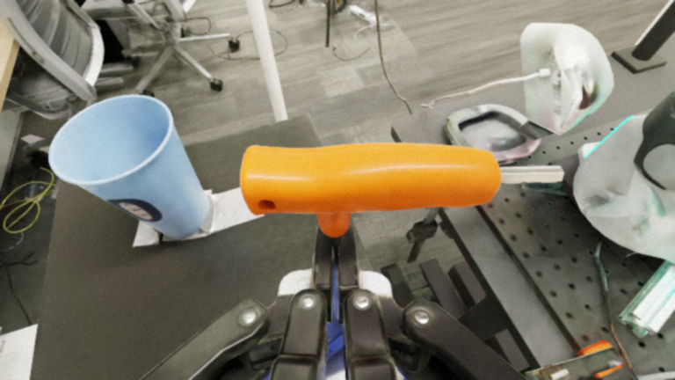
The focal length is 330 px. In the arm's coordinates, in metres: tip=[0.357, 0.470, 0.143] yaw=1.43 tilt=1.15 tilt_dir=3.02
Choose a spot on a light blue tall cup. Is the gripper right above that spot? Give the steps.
Light blue tall cup: at (113, 164)
Where the gripper would land: (340, 296)
Gap right in the picture ≈ -0.209 m
Gap up in the picture ≈ 0.121 m
Picture right, in the arm's axes = (cos(yaw), sin(yaw)) = (cos(1.43), sin(1.43)) = (0.140, 0.990)
Picture up, in the arm's axes = (-sin(yaw), cos(yaw)) = (-0.990, 0.140)
Move = gap right × picture right + gap up × picture up = -0.209 × (0.140, 0.990) + 0.121 × (-0.990, 0.140) = (-0.149, -0.190) m
Goal = tip + move = (0.357, 0.470) + (-0.149, -0.190) = (0.208, 0.280) m
Distance to move = √((-0.149)² + (-0.190)²) = 0.241 m
Lined up (within 0.02 m)? 0.241 ≥ 0.02, so no
